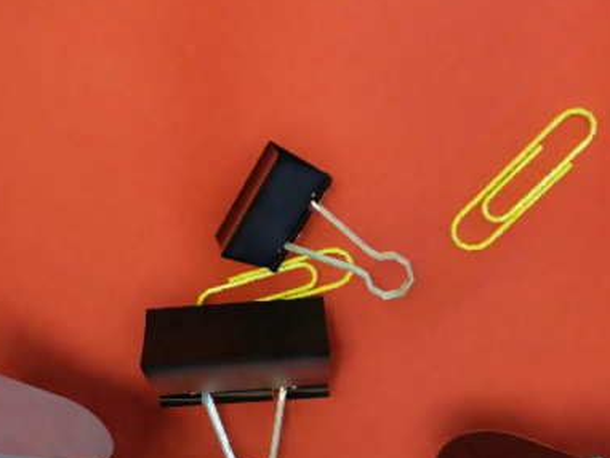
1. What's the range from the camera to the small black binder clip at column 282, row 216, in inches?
Depth: 4.4 in.
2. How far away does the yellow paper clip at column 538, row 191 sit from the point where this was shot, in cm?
It's 11.7 cm away.
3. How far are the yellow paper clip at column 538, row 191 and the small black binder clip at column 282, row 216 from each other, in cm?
approx 4.0 cm
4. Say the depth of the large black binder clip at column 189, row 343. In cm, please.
Its depth is about 11.5 cm.
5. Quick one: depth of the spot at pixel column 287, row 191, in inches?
About 4.3 in.
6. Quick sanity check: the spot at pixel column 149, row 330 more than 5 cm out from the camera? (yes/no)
Yes
